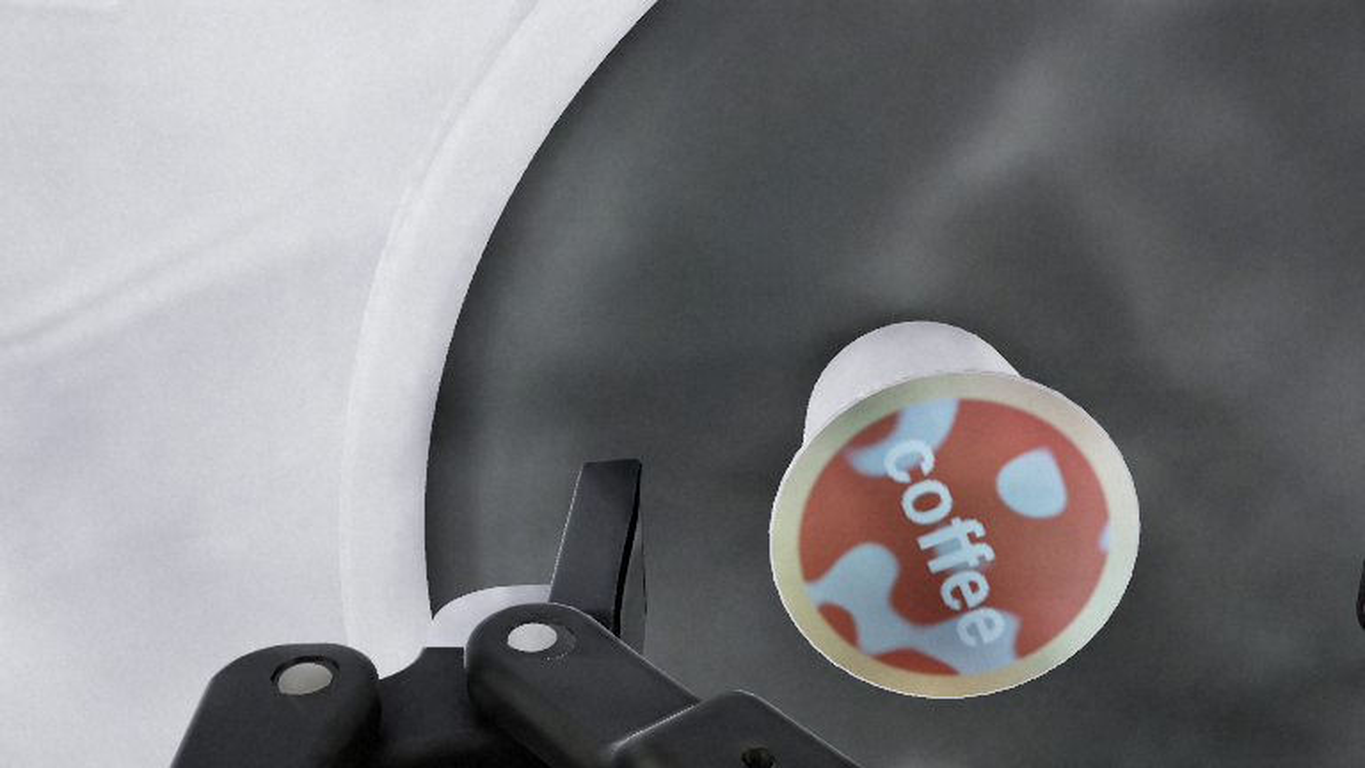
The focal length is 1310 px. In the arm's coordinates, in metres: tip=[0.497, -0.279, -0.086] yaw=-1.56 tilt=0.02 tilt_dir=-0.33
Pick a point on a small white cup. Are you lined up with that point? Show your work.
Small white cup: pixel (923, 585)
Going straight down, the gripper lands at: (974, 462)
Offset right in the image ≈ -0.005 m
Offset up in the image ≈ -0.019 m
Image right, in the arm's axes = (cos(yaw), sin(yaw)) = (cos(-1.56), sin(-1.56)) = (0.011, -1.000)
Image up, in the arm's axes = (-sin(yaw), cos(yaw)) = (1.000, 0.011)
Move = offset right × image right + offset up × image up = -0.005 × (0.011, -1.000) + (-0.019) × (1.000, 0.011) = (-0.019, 0.005) m
Goal = tip + move = (0.497, -0.279) + (-0.019, 0.005) = (0.478, -0.274) m
Distance to move = √((-0.019)² + 0.005²) = 0.01965 m
Lined up (within 0.02 m)? 0.01965 < 0.02, so yes
